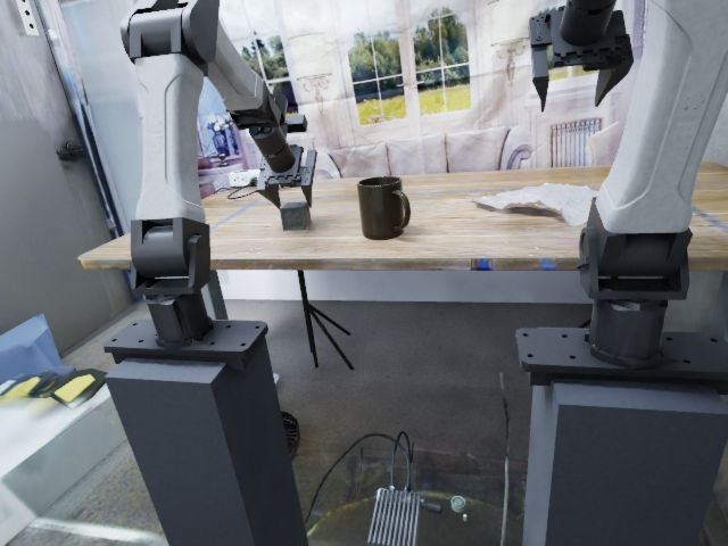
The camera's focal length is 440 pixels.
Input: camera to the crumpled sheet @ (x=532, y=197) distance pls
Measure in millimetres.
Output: about 1010 millimetres
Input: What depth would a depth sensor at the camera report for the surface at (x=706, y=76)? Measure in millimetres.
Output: about 298 millimetres
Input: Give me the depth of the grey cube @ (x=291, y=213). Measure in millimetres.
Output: about 980 millimetres
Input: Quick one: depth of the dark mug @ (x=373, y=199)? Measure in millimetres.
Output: about 843 millimetres
